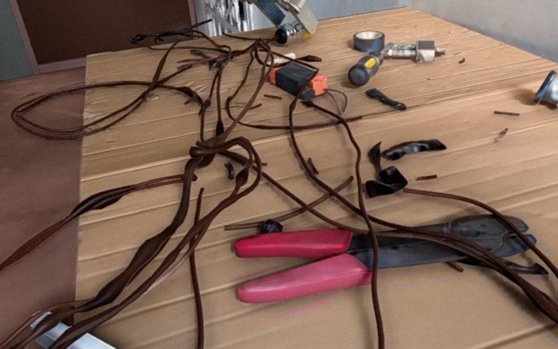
Which one is farther, camera-wise: the brown wire located at (3, 344) or the point at (392, 27)?

the point at (392, 27)

how far away is the red handled wire stripper located at (352, 262) from the camera in this shot
A rough figure will do.

29 cm

So how far away from us is the point at (99, 278) in this picture? A rough figure will do.

31 cm

Which is the far one, the long dark wire located at (538, 299) or the point at (89, 134)?

the point at (89, 134)

Camera-to-point at (155, 234) range? A rough figure will do.

34 cm

What distance is the point at (417, 348) from the camera at? A rough figure will do.

25 cm

